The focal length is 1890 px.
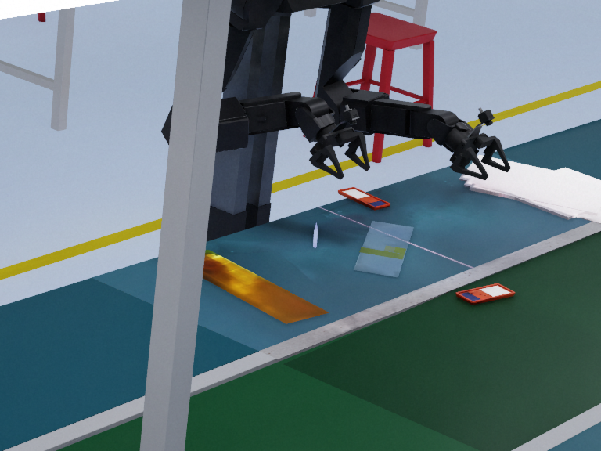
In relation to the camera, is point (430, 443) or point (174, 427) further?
point (430, 443)

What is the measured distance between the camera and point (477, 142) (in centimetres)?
438.4

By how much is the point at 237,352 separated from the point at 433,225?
887 mm

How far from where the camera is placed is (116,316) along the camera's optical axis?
3.525 meters

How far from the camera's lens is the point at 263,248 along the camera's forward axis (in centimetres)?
393.7

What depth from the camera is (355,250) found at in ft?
13.090

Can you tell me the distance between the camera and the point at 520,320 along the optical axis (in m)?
3.746

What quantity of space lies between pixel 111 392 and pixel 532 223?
4.528 ft

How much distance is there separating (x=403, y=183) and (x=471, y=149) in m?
0.198

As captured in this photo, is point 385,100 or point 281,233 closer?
point 281,233

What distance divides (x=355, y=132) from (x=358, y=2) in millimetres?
322

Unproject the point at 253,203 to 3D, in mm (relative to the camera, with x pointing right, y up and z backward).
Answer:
(-113, 52, -4569)

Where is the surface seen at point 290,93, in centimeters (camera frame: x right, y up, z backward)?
(-2.3, 30.6, -438.0)

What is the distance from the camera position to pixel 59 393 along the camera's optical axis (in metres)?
3.200

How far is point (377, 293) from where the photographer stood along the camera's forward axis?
3.780m

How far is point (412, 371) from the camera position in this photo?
3.460 m

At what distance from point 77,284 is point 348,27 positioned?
114.4 cm

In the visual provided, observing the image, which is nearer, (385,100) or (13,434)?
(13,434)

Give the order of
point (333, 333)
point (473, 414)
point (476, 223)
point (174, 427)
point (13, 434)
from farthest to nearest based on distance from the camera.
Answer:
point (476, 223)
point (333, 333)
point (473, 414)
point (13, 434)
point (174, 427)

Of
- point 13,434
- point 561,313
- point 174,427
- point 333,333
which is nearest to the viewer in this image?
point 174,427

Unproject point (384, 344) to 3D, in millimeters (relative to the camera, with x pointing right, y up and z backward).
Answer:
(159, -225, -3559)

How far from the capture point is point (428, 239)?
13.444 ft

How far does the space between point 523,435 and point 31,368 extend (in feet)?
2.823
